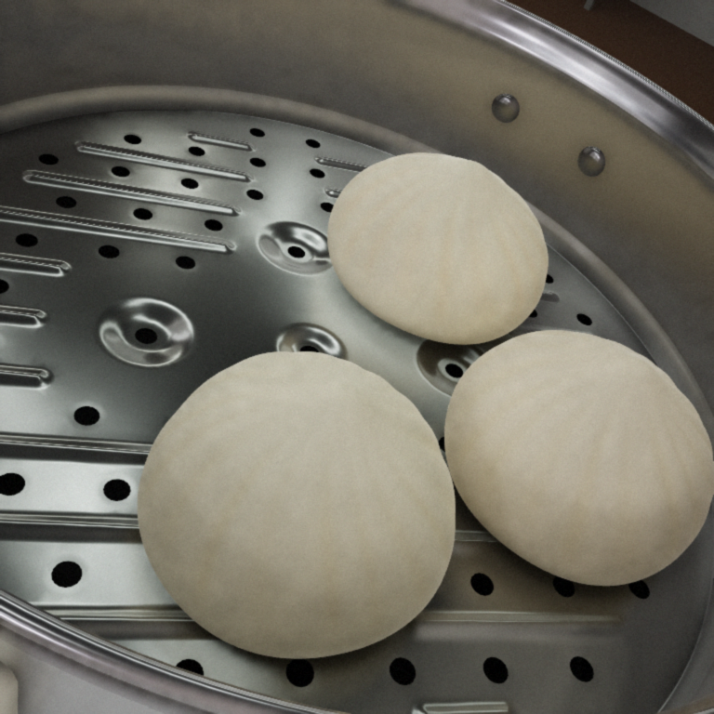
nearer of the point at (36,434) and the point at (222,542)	point at (222,542)
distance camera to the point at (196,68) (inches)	13.0
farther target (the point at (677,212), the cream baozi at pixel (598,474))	point at (677,212)
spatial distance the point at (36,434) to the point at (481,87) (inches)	9.1
